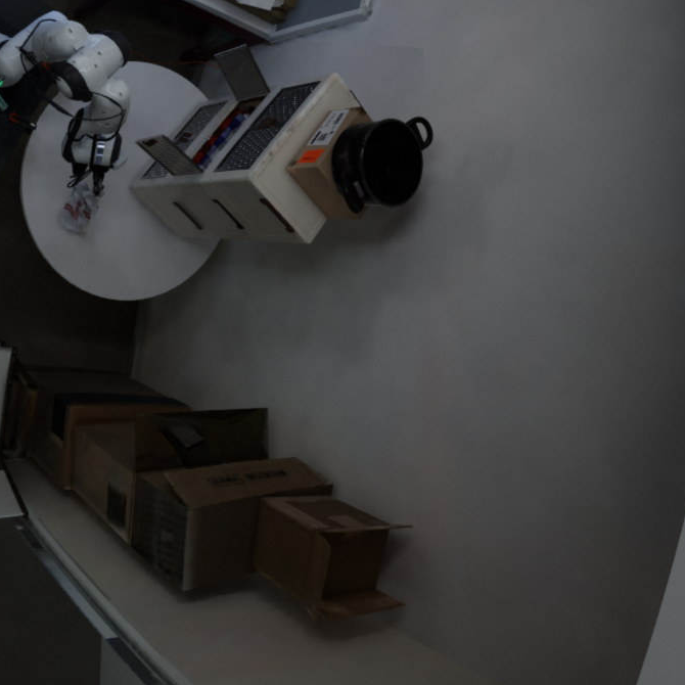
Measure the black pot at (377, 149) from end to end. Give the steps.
True span ≈ 24.1 cm
Endpoints: (377, 121), (390, 207)
Span in pixels = √((390 - 377)² + (207 - 121)²) = 87 px
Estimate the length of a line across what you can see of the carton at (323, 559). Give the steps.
True span ≈ 38.3 cm
Endpoints: (253, 552), (381, 565)
Span in pixels = √((381 - 253)² + (565 - 552)²) = 129 px
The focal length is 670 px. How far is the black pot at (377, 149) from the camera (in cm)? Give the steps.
Depth = focal length × true span / span in pixels = 670 × 24.1 / 87 = 185.6 cm
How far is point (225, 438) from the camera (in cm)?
217.6
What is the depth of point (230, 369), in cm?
258.2
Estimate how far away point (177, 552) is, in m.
1.74
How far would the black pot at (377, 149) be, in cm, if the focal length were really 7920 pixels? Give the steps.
Depth = focal length × true span / span in pixels = 7920 × 24.1 / 87 = 2193.9 cm
